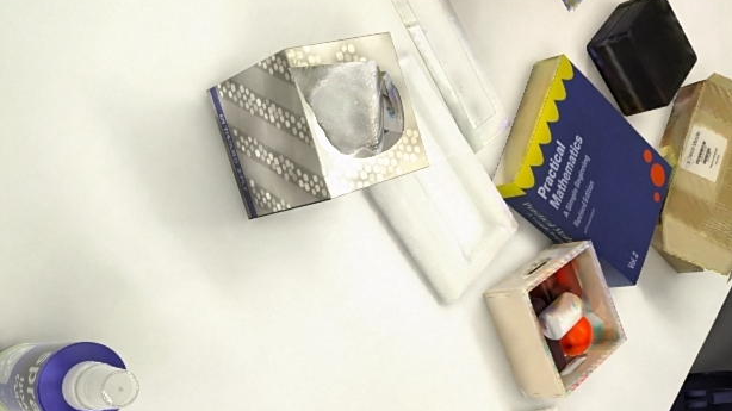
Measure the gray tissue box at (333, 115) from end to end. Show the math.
Physical size ≈ 16.4 cm
Opposite edges: (226, 150), (407, 91)
Size in pixels = √((407 - 226)² + (150 - 91)²) = 190 px
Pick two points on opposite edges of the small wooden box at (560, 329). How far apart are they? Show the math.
Physical size ≈ 14.9 cm
Opposite edges: (532, 258), (582, 382)
Size in pixels = √((582 - 532)² + (382 - 258)²) = 134 px
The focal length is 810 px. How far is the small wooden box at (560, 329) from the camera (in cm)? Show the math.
Depth = focal length × physical size / size in pixels = 810 × 14.9 / 134 = 90.1 cm
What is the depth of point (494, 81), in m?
0.933
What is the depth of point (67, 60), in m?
0.617
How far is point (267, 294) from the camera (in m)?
0.711
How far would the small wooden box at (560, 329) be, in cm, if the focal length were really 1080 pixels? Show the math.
Depth = focal length × physical size / size in pixels = 1080 × 14.9 / 134 = 120.1 cm
